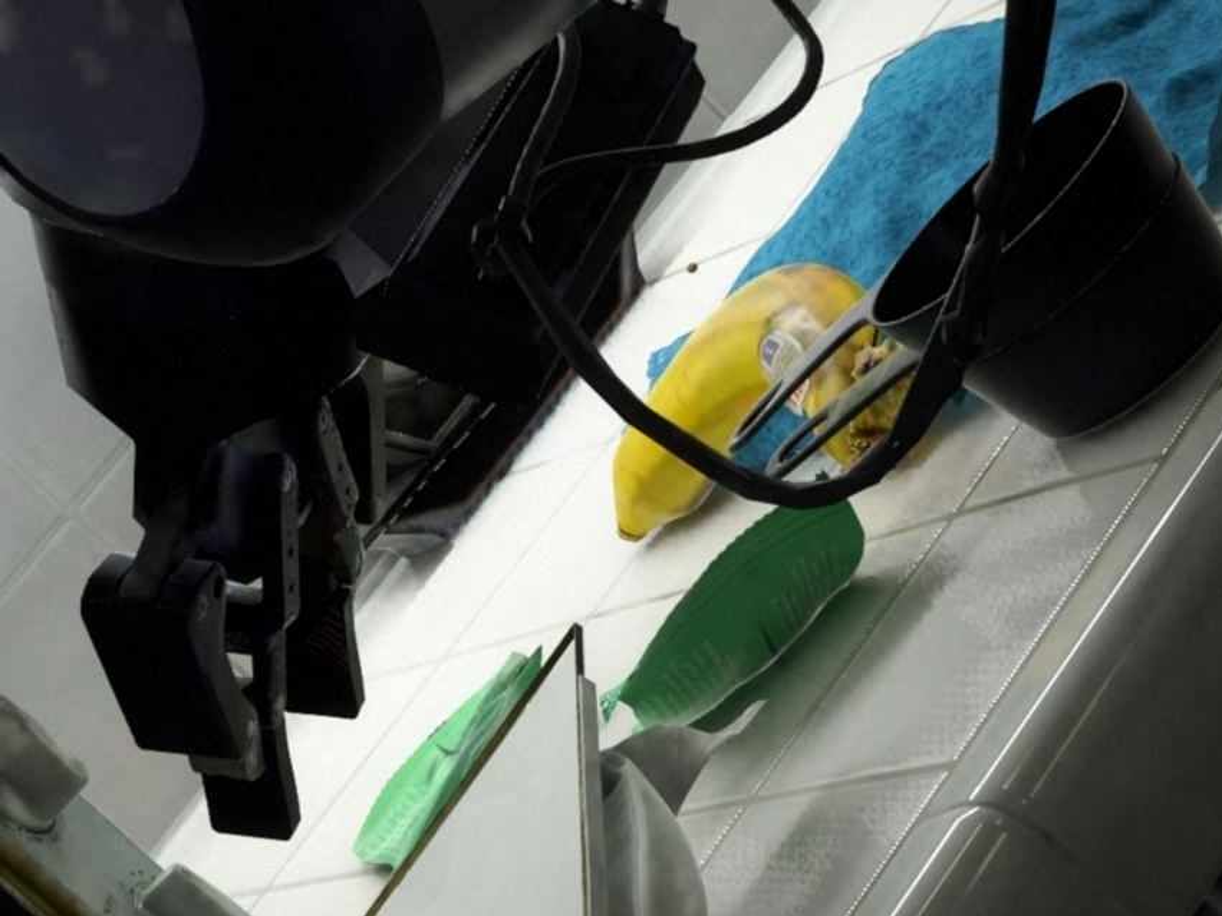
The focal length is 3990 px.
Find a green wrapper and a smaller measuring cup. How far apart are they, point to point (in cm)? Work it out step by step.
Green wrapper: pixel (745, 618), depth ~ 116.2 cm
Smaller measuring cup: pixel (1193, 289), depth ~ 109.7 cm
Offset across the image ~ 15.2 cm
Depth offset = 116.2 - 109.7 = 6.5 cm
Distance = sqrt(offset across the image**2 + depth offset**2) = sqrt(15.2**2 + 6.5**2) = 16.5 cm
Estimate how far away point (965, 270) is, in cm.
68.4
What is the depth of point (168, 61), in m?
0.70
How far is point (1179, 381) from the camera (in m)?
1.10
